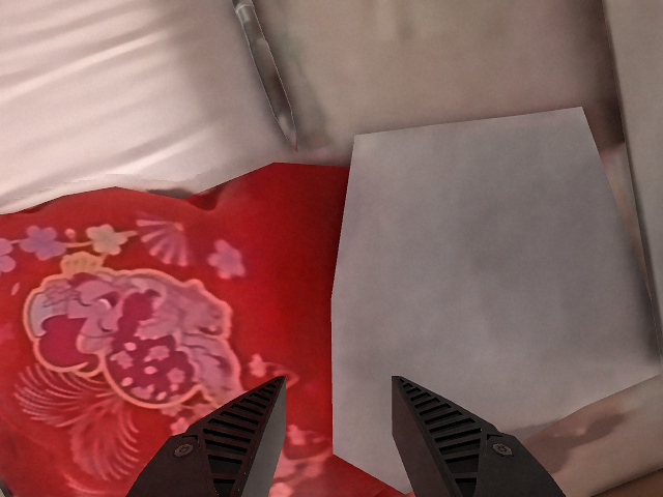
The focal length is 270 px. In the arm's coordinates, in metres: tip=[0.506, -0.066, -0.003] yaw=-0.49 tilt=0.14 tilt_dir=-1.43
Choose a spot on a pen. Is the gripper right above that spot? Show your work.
Pen: pixel (268, 78)
Spot straight below the gripper: (333, 370)
Offset right in the picture ≈ -0.034 m
Offset up in the picture ≈ 0.164 m
Picture right, in the arm's axes = (cos(yaw), sin(yaw)) = (cos(-0.49), sin(-0.49)) = (0.882, -0.471)
Picture up, in the arm's axes = (-sin(yaw), cos(yaw)) = (0.471, 0.882)
Move = offset right × picture right + offset up × picture up = -0.034 × (0.882, -0.471) + 0.164 × (0.471, 0.882) = (0.047, 0.161) m
Goal = tip + move = (0.506, -0.066) + (0.047, 0.161) = (0.553, 0.095) m
Length of the move = √(0.047² + 0.161²) = 0.168 m
Lined up (within 0.02 m)? 0.168 ≥ 0.02, so no
